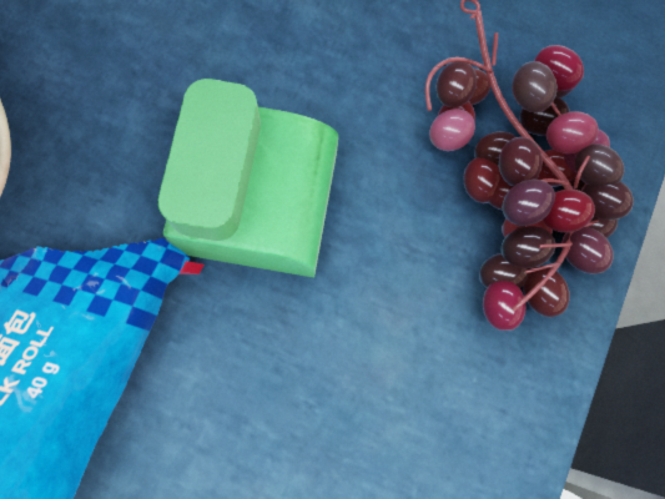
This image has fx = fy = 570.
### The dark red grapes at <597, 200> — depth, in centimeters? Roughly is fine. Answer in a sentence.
That's 24 centimeters.

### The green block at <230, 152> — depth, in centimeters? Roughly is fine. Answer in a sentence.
That's 22 centimeters.

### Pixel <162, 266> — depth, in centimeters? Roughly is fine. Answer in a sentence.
That's 24 centimeters.

